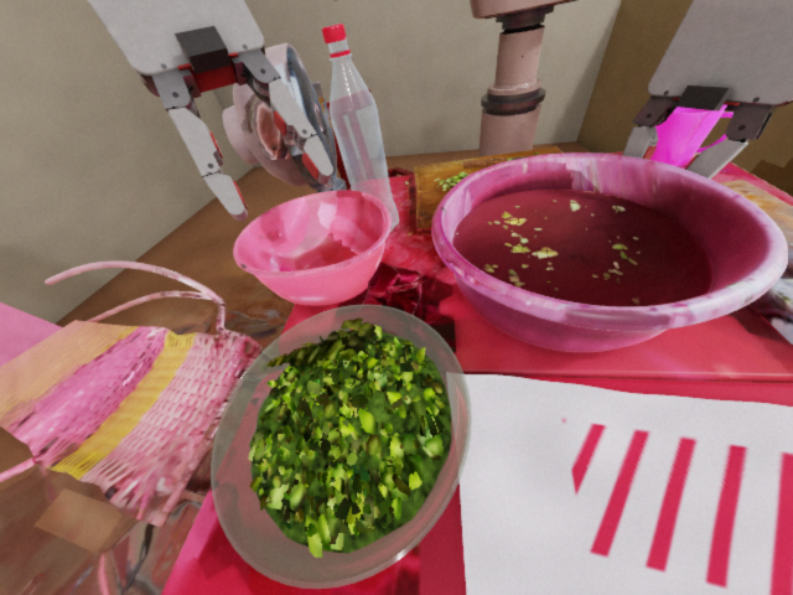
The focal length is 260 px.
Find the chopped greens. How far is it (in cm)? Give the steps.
Pixel: (341, 431)
Opposite edges: (251, 488), (444, 386)
Apparent span = √((444 − 251)² + (488 − 386)²) = 218 px
True span ≈ 19.8 cm
Distance from the camera = focal length × true span / apparent span = 260 × 19.8 / 218 = 23.6 cm
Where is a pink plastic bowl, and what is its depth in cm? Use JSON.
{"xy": [302, 233], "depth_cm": 51.3}
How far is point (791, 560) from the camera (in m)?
0.191
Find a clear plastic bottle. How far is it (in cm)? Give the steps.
Pixel: (358, 149)
Opposite edges: (337, 141), (380, 132)
Apparent span = √((380 − 337)² + (141 − 132)²) = 44 px
True span ≈ 7.2 cm
Distance from the camera = focal length × true span / apparent span = 260 × 7.2 / 44 = 42.5 cm
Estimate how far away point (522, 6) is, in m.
0.545
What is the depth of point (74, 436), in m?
0.739
